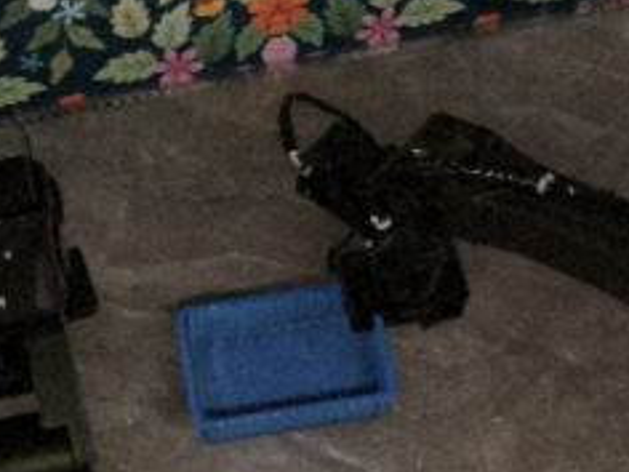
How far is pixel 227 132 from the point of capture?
1307mm

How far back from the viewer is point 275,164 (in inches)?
50.51

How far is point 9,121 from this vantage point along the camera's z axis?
1.335m

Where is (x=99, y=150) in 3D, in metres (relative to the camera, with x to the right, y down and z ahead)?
(-0.248, -0.098, 1.290)

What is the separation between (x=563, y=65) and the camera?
1366mm

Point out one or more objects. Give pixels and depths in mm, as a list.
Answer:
- blue bin (251, 380): 1133 mm

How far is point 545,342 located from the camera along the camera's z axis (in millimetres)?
1170

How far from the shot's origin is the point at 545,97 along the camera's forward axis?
1.340 metres

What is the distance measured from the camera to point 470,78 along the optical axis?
4.442 ft

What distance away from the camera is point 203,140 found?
1.300 m

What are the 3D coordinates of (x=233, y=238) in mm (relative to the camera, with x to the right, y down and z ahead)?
(-90, 3, 1228)
